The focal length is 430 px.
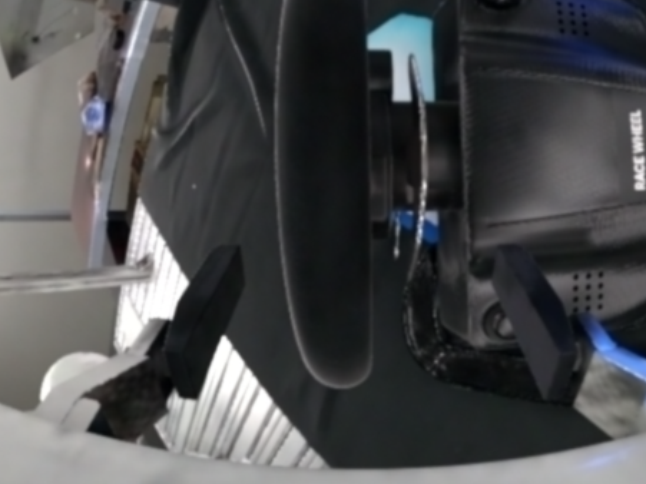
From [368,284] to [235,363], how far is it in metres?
0.575

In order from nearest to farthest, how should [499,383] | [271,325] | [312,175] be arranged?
[312,175] < [499,383] < [271,325]

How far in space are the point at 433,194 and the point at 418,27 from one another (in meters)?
0.250

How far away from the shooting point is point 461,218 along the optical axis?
253 millimetres

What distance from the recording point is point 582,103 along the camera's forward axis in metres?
0.191

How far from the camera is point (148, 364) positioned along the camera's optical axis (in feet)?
0.292

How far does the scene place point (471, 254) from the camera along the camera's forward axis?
0.217m

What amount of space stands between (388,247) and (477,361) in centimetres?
15.3

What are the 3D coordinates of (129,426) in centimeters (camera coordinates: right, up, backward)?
(-4.4, -4.3, -8.6)

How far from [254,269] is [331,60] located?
1.652ft

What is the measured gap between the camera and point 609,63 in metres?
0.195

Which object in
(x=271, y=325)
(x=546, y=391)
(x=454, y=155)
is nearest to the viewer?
(x=546, y=391)

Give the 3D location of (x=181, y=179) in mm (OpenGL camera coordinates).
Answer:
(-261, 109, -760)

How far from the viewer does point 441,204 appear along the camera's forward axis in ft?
0.808

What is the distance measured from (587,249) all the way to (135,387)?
229mm

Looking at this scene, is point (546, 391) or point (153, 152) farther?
point (153, 152)

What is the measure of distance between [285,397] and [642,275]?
1.600 feet

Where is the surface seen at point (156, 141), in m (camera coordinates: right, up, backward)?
(-0.345, 0.199, -0.828)

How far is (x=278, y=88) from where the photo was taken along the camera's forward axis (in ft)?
0.448

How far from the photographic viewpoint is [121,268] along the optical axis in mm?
848

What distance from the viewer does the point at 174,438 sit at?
924 mm

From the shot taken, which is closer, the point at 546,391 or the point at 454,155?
the point at 546,391

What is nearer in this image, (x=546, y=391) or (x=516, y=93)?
(x=546, y=391)
